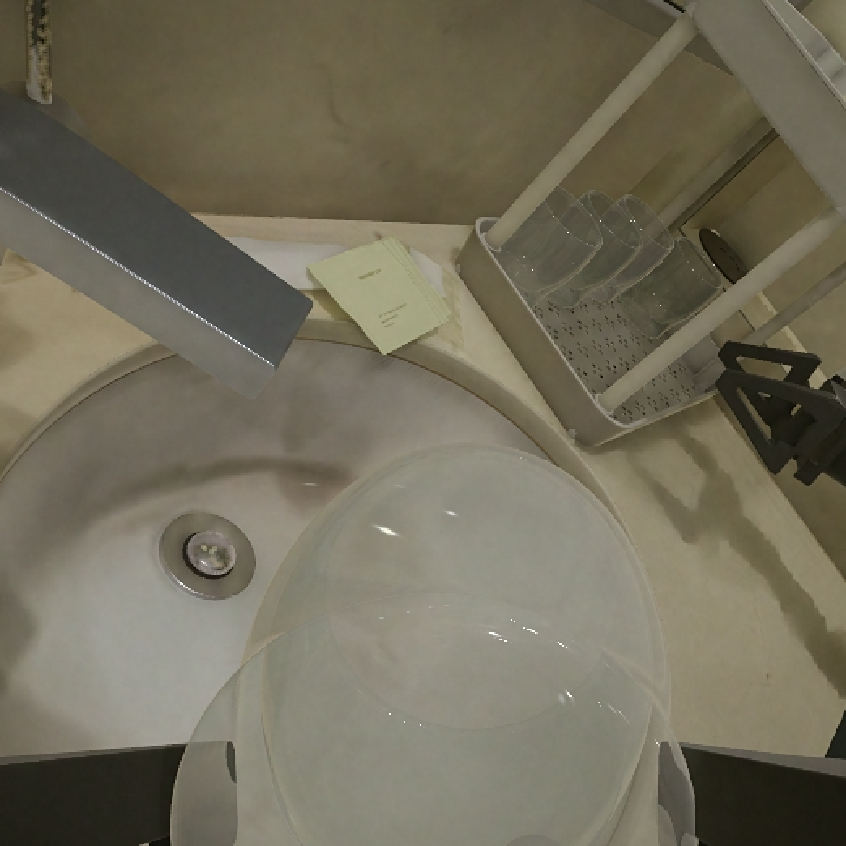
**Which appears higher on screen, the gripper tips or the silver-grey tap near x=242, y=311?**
The silver-grey tap near x=242, y=311.

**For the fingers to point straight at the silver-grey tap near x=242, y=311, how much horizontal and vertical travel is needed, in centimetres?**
8.1 cm to the left / 8.4 cm up.

